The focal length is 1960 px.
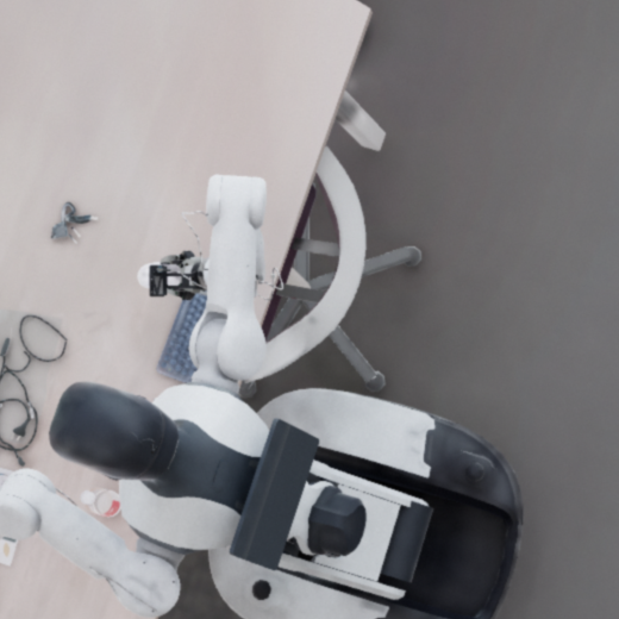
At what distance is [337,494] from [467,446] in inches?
22.24

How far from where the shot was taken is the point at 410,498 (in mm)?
4425

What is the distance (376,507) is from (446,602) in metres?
0.445

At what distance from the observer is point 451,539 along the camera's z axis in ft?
15.422

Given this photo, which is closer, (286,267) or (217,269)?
(217,269)

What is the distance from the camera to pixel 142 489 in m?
3.711

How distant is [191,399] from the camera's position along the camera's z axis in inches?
147.19

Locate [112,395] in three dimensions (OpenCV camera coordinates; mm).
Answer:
(-349, 153, 3480)

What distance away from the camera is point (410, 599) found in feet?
15.440

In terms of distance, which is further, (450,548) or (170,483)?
(450,548)

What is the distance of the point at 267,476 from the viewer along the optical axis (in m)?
3.719

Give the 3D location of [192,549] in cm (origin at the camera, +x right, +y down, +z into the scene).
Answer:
(-23.0, 47.0, 384.7)

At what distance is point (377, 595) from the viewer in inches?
181.21

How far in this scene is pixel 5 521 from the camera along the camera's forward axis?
12.220 ft

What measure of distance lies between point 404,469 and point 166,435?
1190mm

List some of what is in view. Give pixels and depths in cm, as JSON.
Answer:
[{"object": "clear water bottle", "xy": [106, 508], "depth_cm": 425.5}]

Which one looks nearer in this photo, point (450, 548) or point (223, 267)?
point (223, 267)

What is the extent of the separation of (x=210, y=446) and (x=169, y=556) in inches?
9.64
